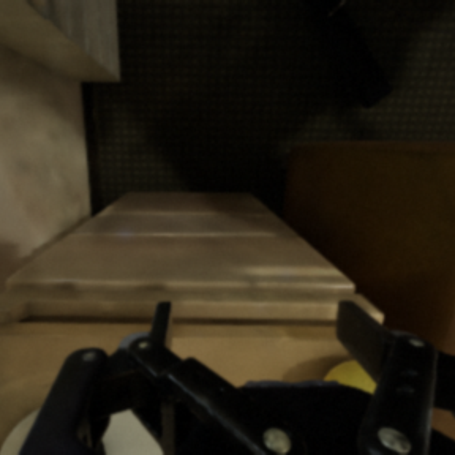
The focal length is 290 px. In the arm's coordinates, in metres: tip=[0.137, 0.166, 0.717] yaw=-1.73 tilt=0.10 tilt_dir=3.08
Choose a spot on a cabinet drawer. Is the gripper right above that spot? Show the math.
Cabinet drawer: pixel (239, 274)
Going straight down, the gripper lands at: (204, 172)
Offset right in the picture ~ 0.019 m
Offset up in the picture ~ -0.055 m
Picture right, in the arm's axes = (cos(yaw), sin(yaw)) = (cos(-1.73), sin(-1.73)) = (-0.159, -0.987)
Picture up, in the arm's axes = (-sin(yaw), cos(yaw)) = (0.987, -0.159)
Move = offset right * picture right + offset up * picture up = 0.019 * (-0.159, -0.987) + (-0.055) * (0.987, -0.159) = (-0.057, -0.010) m
New position = tip + move = (0.137, 0.166) + (-0.057, -0.010) = (0.080, 0.156) m
Length of the move = sqrt((-0.057)**2 + (-0.010)**2) = 0.058 m
Lined up (within 0.02 m)? 0.058 >= 0.02, so no
